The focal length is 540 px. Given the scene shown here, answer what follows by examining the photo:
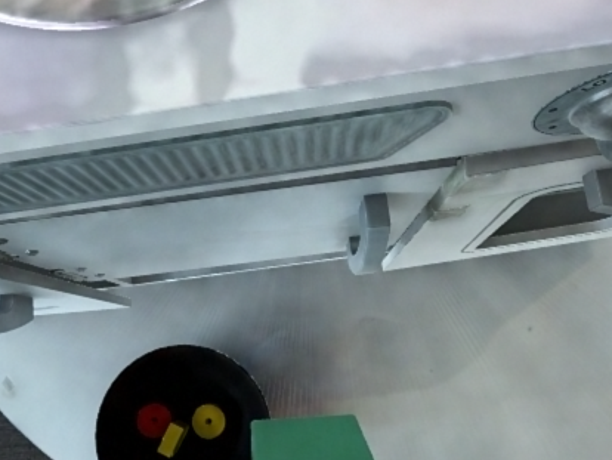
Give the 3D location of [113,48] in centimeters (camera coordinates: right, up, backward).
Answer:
(-5.3, 4.9, -15.1)

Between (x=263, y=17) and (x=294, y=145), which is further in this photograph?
(x=294, y=145)

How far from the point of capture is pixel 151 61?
0.150 metres

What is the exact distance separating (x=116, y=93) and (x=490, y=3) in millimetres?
102

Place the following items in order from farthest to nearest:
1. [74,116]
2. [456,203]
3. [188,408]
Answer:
[188,408] > [456,203] > [74,116]

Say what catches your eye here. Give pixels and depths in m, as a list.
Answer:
- green block (312, 454): 0.142 m

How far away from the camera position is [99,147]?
17.3 centimetres

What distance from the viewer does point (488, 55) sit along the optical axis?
0.149 m

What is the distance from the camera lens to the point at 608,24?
0.150 m

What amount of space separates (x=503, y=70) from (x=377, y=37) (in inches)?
1.38

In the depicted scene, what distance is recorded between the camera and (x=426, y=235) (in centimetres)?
36.7

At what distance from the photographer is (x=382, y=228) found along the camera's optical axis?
26.4 centimetres

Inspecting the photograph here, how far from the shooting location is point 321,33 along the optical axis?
151 mm

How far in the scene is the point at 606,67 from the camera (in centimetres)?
17.2

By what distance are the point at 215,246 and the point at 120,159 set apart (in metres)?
0.160

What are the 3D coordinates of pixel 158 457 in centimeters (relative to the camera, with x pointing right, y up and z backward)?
(-15.7, -24.2, -54.3)

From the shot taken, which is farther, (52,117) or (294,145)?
(294,145)

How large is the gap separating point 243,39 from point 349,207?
0.147m
